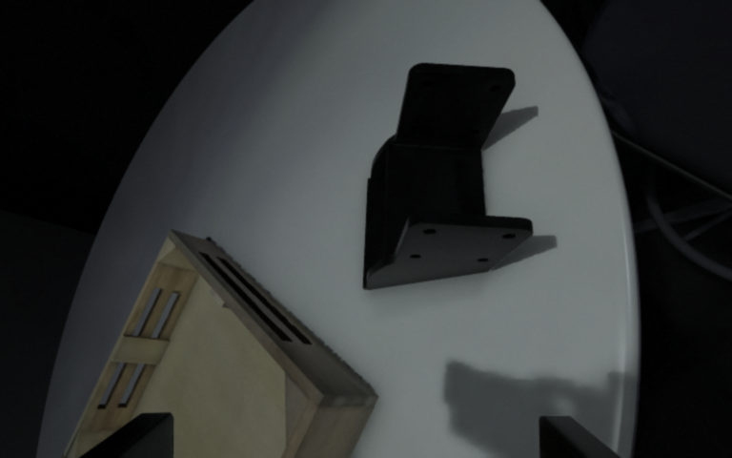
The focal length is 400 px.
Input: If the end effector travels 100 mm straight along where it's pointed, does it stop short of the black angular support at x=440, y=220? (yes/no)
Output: No.
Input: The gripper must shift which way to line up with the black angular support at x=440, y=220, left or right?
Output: Right.
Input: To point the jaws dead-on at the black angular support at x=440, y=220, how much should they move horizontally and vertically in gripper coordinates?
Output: Right: 35 mm, up: 62 mm.
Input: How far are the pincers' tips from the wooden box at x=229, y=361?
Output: Approximately 310 mm.
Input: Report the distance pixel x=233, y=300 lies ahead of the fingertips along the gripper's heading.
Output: Approximately 210 mm.
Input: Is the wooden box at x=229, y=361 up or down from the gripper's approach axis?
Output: Down.
